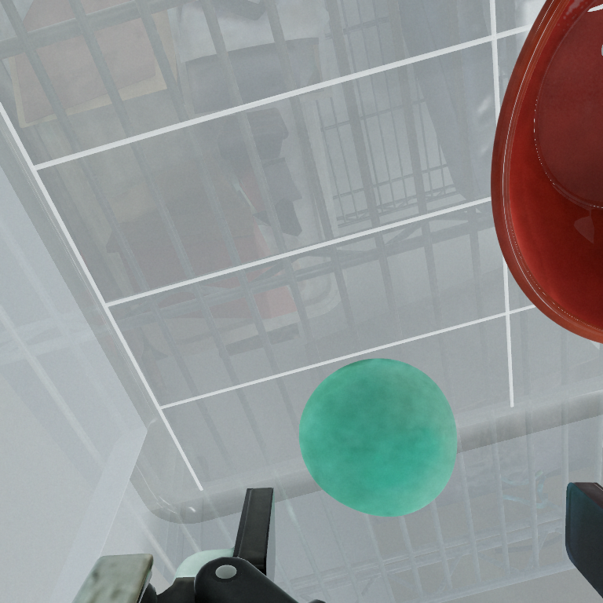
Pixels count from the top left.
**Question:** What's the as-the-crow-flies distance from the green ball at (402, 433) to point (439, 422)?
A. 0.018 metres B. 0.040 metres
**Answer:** A. 0.018 metres

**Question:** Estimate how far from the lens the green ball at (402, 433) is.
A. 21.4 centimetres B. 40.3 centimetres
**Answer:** A. 21.4 centimetres

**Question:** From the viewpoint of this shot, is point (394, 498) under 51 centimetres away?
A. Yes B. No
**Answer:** A. Yes

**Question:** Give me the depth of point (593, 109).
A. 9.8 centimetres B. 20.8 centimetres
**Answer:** B. 20.8 centimetres

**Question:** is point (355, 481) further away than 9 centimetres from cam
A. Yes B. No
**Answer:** A. Yes

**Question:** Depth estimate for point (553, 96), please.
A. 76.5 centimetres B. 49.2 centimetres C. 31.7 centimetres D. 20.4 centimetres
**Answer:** D. 20.4 centimetres

